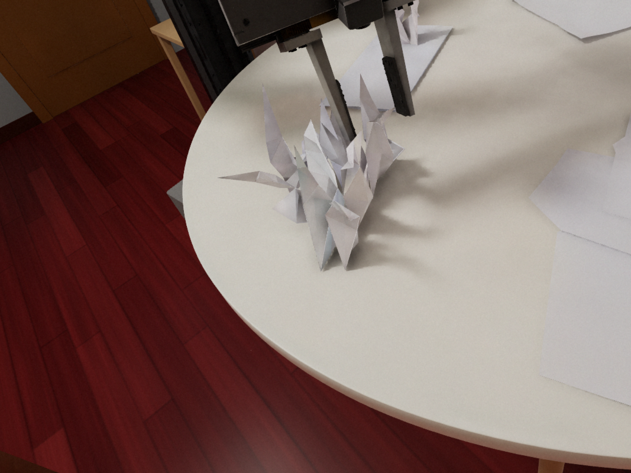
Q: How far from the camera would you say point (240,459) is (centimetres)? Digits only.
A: 102.1
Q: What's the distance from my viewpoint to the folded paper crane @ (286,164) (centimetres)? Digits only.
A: 38.7
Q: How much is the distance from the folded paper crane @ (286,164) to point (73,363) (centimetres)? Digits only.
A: 130.0
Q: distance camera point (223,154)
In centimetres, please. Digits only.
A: 50.3
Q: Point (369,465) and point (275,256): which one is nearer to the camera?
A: point (275,256)
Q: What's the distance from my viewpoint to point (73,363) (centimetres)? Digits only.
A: 135.8
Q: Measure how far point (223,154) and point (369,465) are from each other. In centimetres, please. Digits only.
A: 77.9
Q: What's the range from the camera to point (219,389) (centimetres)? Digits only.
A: 116.1
